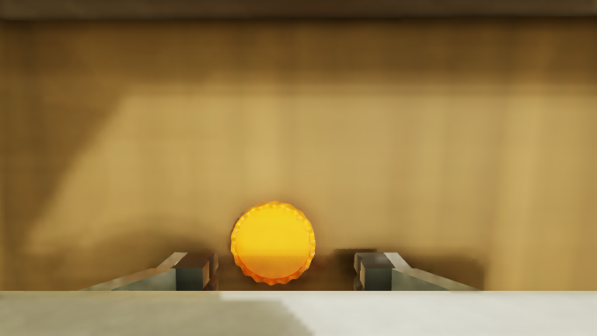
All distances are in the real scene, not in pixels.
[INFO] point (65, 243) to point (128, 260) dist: 2.6cm.
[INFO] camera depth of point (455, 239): 11.8cm.
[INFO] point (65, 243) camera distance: 12.3cm.
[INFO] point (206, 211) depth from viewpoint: 11.9cm.
